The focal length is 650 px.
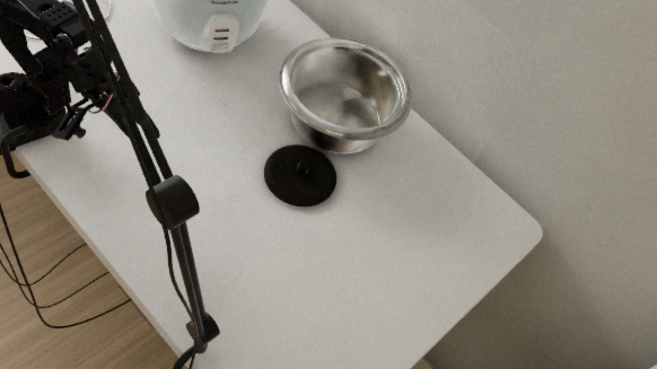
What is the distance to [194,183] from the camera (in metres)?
1.032

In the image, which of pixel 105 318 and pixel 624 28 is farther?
pixel 105 318

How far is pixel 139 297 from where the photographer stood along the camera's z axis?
0.907 m

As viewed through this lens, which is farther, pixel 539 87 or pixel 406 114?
pixel 406 114

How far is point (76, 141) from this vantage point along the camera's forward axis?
103.1 centimetres

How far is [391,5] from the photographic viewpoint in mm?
1136

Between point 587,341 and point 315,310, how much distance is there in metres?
0.564

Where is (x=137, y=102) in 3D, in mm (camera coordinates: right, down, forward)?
(-161, -70, 552)

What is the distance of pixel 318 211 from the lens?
1.051 meters

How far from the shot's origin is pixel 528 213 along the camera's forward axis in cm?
114.1

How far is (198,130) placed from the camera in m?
1.094

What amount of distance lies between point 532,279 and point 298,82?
0.570 metres

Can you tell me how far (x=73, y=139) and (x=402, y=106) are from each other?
53.0 cm

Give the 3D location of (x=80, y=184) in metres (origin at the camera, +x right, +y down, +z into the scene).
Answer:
(-0.374, 0.000, 0.989)

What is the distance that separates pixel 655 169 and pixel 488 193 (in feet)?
0.962

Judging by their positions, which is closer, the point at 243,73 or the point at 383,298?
the point at 383,298

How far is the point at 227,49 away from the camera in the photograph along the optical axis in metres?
1.150
